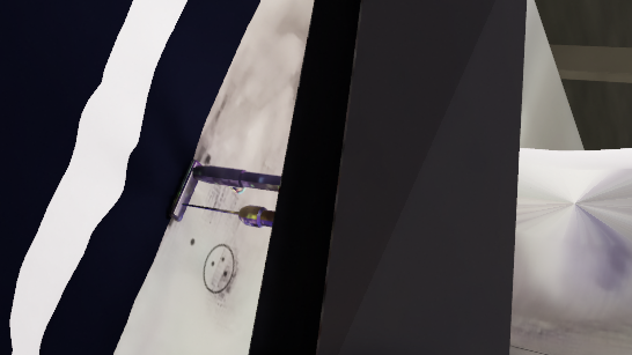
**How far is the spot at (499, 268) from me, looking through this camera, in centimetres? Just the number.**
10.3

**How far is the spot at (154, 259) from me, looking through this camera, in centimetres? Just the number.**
38.6

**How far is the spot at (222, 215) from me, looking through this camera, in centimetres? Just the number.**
42.4

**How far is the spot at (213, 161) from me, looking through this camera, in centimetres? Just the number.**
41.4

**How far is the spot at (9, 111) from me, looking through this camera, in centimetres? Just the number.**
31.1

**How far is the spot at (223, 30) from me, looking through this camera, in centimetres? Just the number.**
40.7

